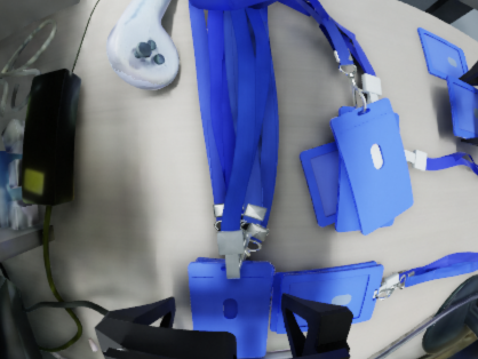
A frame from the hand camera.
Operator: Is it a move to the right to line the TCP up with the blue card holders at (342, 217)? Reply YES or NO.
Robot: YES.
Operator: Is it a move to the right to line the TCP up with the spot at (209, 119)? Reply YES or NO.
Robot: NO.
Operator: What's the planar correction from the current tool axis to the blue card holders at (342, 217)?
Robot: Right by 10.0 cm, then up by 6.7 cm.
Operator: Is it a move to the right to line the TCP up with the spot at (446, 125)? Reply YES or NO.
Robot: YES.
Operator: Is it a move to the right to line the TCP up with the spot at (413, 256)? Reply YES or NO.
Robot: YES.
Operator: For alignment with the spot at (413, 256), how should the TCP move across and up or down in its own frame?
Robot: Right by 21.0 cm, then up by 1.2 cm.
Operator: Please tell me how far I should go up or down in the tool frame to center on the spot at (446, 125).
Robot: Up by 16.5 cm.
